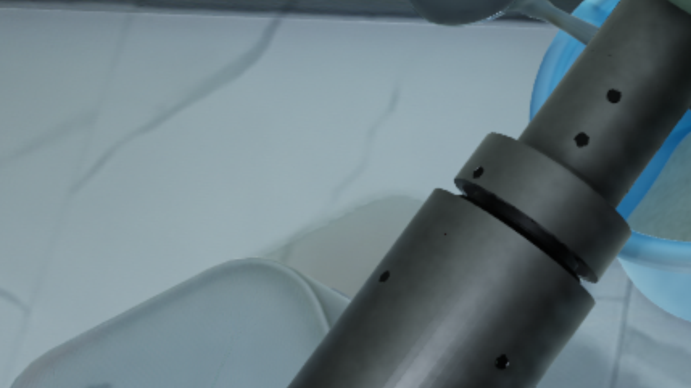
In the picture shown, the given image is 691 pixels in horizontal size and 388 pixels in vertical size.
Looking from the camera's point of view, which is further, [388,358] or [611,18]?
[611,18]

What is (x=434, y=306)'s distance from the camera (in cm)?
38.9

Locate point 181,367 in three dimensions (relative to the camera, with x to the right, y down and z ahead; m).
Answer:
(-0.125, 0.132, 0.866)

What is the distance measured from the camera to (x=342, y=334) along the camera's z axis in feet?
1.327

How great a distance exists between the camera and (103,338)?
2.965 feet

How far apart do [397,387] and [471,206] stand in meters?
0.068

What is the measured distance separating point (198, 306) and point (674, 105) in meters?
0.539

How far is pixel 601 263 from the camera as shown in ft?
1.334

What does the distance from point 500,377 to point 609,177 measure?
8.3cm

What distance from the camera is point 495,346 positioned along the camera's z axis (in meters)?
0.387

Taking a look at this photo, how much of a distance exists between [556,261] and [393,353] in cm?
6.6

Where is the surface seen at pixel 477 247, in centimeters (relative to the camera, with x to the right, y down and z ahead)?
(4.5, 1.8, 39.1)

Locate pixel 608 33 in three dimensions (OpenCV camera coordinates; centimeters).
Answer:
(9.8, -6.0, 42.2)

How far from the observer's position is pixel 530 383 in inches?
15.84

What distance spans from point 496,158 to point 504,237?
3.3cm

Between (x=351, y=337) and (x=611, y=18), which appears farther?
(x=611, y=18)

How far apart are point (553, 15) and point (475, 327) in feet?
1.542

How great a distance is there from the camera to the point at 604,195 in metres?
0.410

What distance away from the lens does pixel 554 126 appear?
1.355 feet

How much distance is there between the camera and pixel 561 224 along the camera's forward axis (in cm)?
39.4
